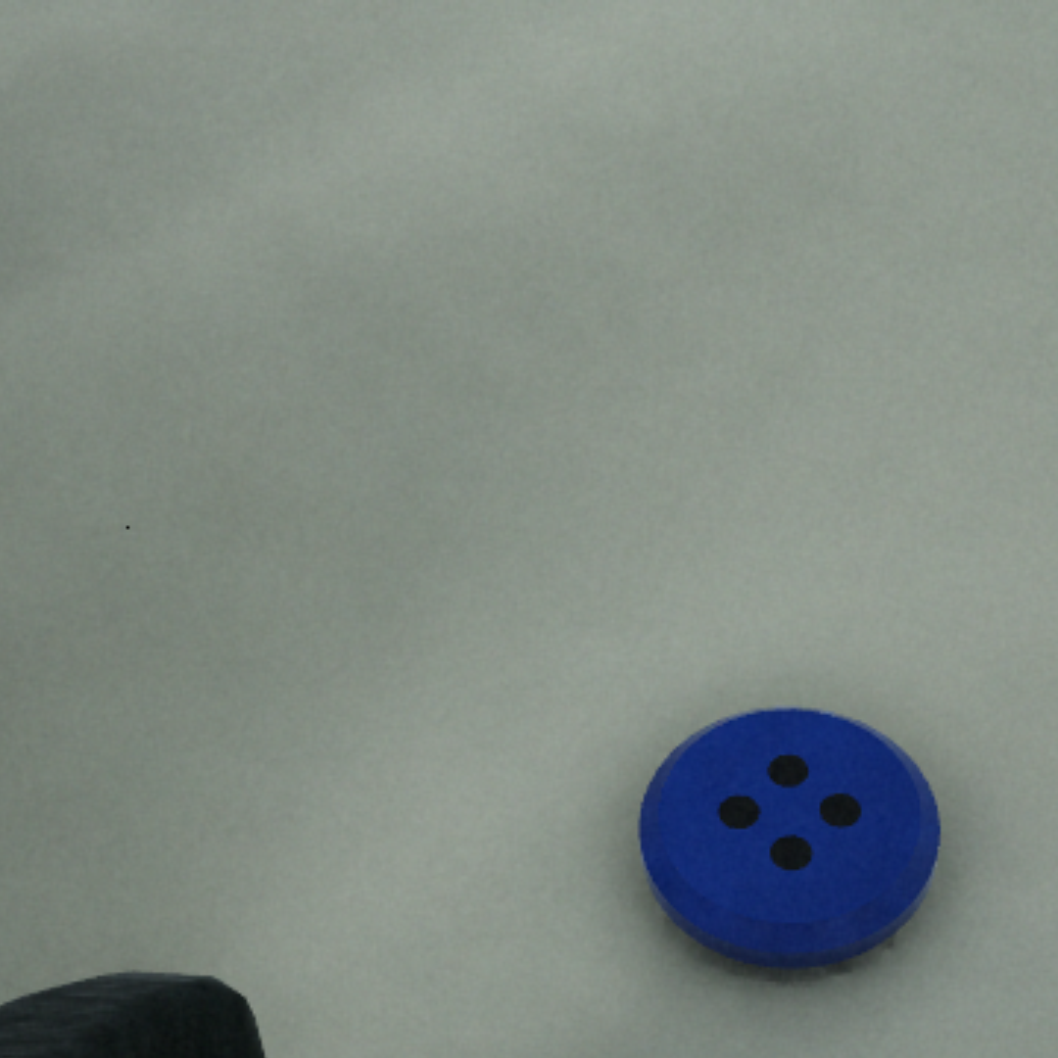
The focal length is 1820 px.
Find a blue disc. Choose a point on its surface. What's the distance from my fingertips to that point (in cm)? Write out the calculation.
Where the fingertips would meet: at (680, 1053), depth ~ 8.0 cm
Blue disc: at (783, 806), depth ~ 13.2 cm
Forward = object depth - fingertip depth = 13.2 - 8.0 = 5.2 cm
Right of the fingertips ~ 0.5 cm
Down from the fingertips ~ -0.6 cm
Distance = sqrt(forward**2 + right**2 + down**2) = sqrt(5.2**2 + 0.5**2 + (-0.6)**2) = 5.3 cm
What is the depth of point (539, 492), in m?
0.162
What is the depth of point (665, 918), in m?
0.132
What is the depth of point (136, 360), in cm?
17.3
